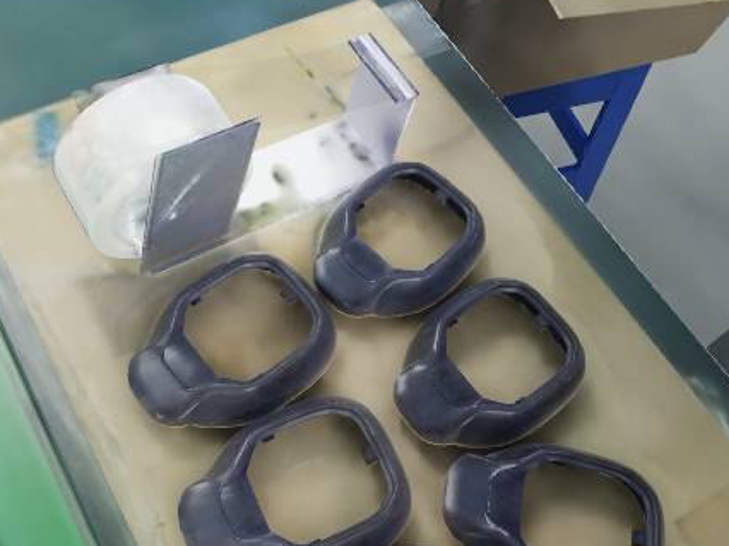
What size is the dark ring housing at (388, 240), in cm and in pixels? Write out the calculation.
True size ≈ 8.7 cm
Opposite edges: (344, 196), (444, 296)
Apparent size = √((444 - 344)² + (296 - 196)²) = 141 px
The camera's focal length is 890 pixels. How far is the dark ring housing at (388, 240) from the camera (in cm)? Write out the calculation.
Depth = focal length · true size / apparent size = 890 · 8.7 / 141 = 54.9 cm
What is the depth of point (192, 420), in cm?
47.8
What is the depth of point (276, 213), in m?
0.573
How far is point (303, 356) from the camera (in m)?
0.490
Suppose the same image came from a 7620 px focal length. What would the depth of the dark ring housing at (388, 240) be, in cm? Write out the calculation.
Depth = focal length · true size / apparent size = 7620 · 8.7 / 141 = 470.2 cm
